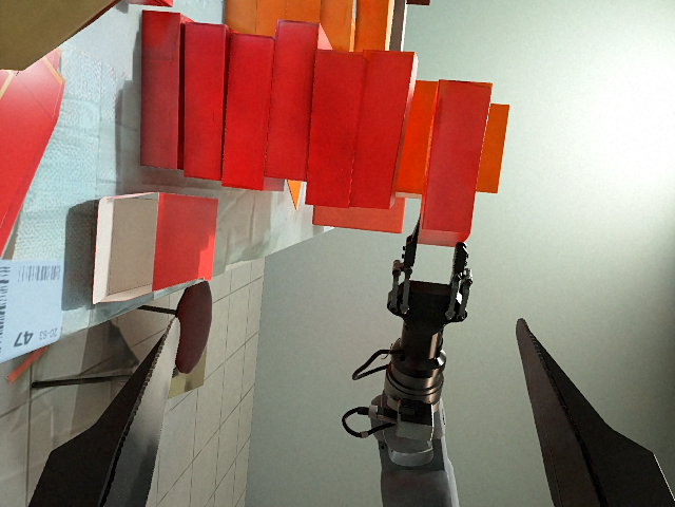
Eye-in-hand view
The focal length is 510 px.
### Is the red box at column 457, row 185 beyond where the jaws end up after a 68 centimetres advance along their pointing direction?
No

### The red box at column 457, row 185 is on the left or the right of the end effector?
My answer: right.

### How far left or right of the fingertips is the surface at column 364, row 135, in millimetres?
24 millimetres to the right, roughly.

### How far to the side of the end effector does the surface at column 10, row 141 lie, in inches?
Looks like 9 inches to the left.

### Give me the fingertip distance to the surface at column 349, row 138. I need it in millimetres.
About 412 millimetres from the surface at column 349, row 138.

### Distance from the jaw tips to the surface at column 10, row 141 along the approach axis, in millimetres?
About 226 millimetres, forward only.

